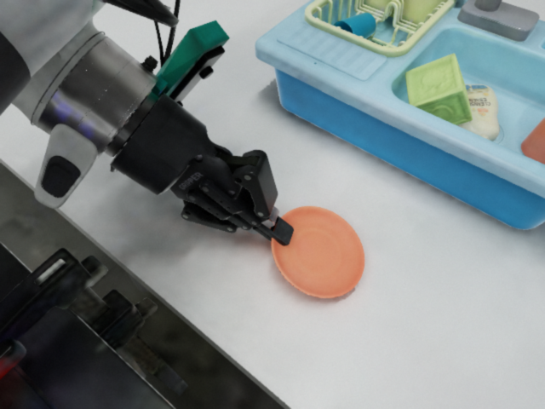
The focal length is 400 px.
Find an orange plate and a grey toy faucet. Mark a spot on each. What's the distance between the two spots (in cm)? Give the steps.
Orange plate: at (337, 250), depth ~ 40.1 cm
Grey toy faucet: at (520, 25), depth ~ 45.8 cm
Gap in the image plane ~ 33.7 cm
Depth gap = 45.8 - 40.1 = 5.7 cm
Distance = sqrt(gap in the image plane**2 + depth gap**2) = sqrt(33.7**2 + 5.7**2) = 34.2 cm
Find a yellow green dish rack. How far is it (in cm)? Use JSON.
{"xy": [423, 14], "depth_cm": 53.8}
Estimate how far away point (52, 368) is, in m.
0.241
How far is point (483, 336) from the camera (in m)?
0.364
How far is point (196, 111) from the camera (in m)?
0.542
